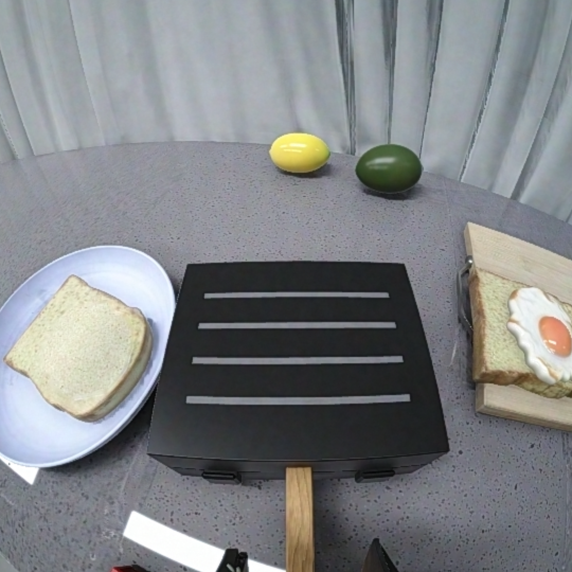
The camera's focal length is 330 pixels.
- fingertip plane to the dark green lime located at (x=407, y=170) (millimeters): 290
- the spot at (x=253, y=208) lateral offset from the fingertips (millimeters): 49 to the left
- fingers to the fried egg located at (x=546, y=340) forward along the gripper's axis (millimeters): 122
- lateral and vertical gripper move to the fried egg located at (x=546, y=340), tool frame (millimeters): 199 to the right / 57 up
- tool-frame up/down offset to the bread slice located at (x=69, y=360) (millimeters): 38 up
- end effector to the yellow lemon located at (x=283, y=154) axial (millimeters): 334
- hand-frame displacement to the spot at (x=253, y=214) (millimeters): 48 to the left / 167 up / 297 forward
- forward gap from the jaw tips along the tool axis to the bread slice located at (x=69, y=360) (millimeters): 132
